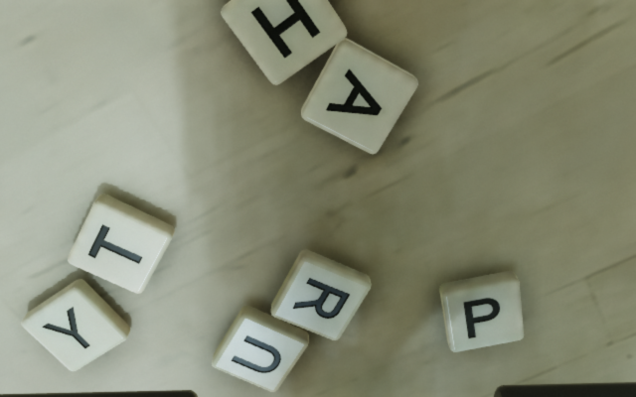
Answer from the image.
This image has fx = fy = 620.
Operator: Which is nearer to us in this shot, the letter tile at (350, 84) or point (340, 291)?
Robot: The letter tile at (350, 84)
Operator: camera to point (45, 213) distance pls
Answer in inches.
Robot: 5.7 in
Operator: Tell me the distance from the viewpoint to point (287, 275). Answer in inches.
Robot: 6.0 in
